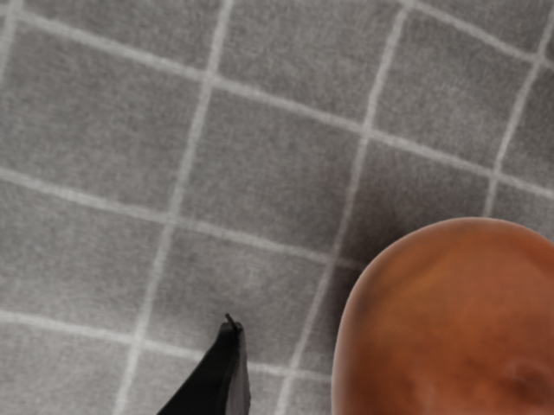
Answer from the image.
If you stretched a string from the spot at (528, 236) straight to the spot at (309, 325), how long would it be? Round it.
Answer: The distance of the spot at (528, 236) from the spot at (309, 325) is about 7cm.
Please report the distance between the lens and the spot at (550, 69). Round it.
Answer: Measured from the camera, the spot at (550, 69) is 13cm away.
How far from the spot at (105, 334) is the spot at (367, 373)? Round it.
Answer: Going straight from the spot at (367, 373) to the spot at (105, 334) covers 8cm.
the spot at (105, 334) or the spot at (528, 236) nearer to camera
Answer: Checking the spot at (105, 334) against the spot at (528, 236), the one with less depth is the spot at (528, 236).
Please tell me the depth of the spot at (309, 325) as seen from the camera. Round it.
Answer: Looking through the camera, the spot at (309, 325) is about 13cm away.
Camera distance of the spot at (367, 373)? Round it.
Answer: The camera is separated from the spot at (367, 373) by 9cm.
Where along the depth axis is the spot at (467, 54), counting from the camera? Round it.
Answer: From where the picture was taken, the spot at (467, 54) is about 13cm away.
Judge whether the spot at (405, 131) lies more than 17cm away from the camera. (Y/N)
Answer: N
